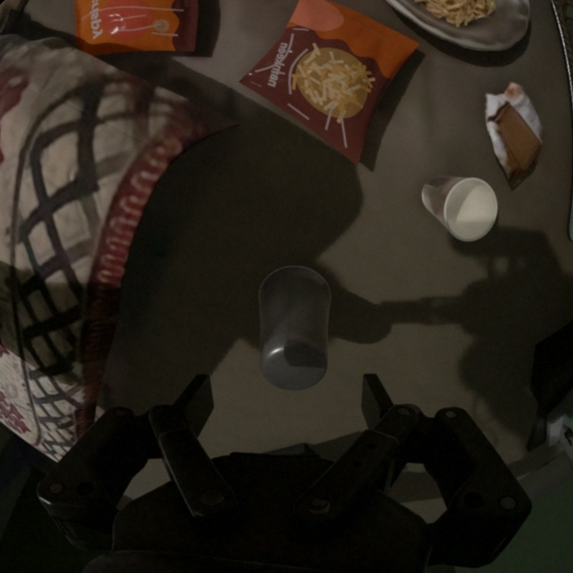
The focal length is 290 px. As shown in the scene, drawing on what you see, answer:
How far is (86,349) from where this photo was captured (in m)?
0.167

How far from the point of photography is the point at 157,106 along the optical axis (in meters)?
0.119

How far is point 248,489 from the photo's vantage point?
2.55 inches

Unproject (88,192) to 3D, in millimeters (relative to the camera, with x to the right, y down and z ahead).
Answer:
(-93, -45, 109)

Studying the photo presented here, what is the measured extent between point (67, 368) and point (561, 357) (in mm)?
593

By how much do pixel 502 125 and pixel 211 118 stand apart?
243mm

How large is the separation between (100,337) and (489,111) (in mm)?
367

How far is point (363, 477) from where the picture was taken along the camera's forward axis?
6.0 cm

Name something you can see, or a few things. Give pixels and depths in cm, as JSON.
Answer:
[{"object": "grey cylinder", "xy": [289, 319], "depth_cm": 22.2}, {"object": "steel snack plate", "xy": [480, 35], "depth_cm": 14.8}, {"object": "wrapped snack", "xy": [515, 119], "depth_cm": 17.4}, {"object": "orange snack packet", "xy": [160, 25], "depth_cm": 15.3}]

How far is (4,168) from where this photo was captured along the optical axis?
3.85 inches

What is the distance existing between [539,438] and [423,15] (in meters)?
0.603

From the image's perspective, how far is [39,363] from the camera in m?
0.168

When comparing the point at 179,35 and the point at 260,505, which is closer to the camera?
the point at 260,505

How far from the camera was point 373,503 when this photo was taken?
57 millimetres

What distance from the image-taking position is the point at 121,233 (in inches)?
4.69

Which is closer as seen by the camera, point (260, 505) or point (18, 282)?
point (260, 505)

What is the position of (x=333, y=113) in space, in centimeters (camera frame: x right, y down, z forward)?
(3.5, -13.5, 19.5)
